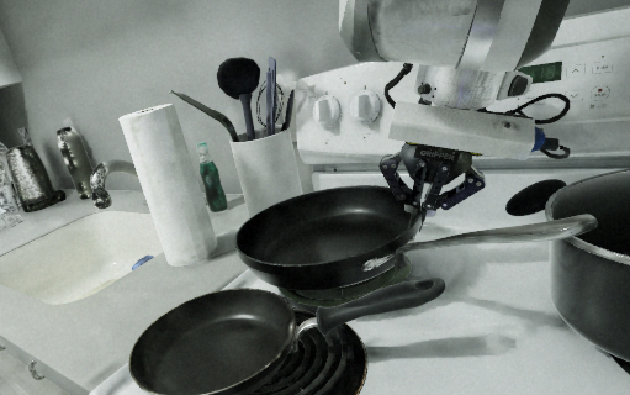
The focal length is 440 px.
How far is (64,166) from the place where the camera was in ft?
5.238

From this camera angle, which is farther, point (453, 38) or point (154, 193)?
point (154, 193)

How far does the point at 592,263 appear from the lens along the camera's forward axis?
1.363ft

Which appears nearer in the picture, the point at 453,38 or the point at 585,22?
the point at 453,38

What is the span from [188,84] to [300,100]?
41.2 centimetres

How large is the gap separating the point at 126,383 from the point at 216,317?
14.1cm

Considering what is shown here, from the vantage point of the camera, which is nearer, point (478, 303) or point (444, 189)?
point (478, 303)

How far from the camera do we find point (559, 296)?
47.4 cm

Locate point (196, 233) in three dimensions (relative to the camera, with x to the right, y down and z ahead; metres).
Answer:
(-0.225, 0.071, 0.786)

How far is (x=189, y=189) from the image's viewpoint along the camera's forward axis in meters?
0.768

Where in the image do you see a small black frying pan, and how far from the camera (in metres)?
(211,362), 0.501 metres

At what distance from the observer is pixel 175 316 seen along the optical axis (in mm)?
565

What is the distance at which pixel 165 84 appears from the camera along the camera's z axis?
44.63 inches

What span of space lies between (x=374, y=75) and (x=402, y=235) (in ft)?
0.975

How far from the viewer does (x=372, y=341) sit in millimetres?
523

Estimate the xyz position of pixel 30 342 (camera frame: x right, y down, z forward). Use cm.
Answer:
(-45.5, 23.2, 62.5)

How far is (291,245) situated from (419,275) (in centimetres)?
19.5

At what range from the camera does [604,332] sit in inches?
16.71
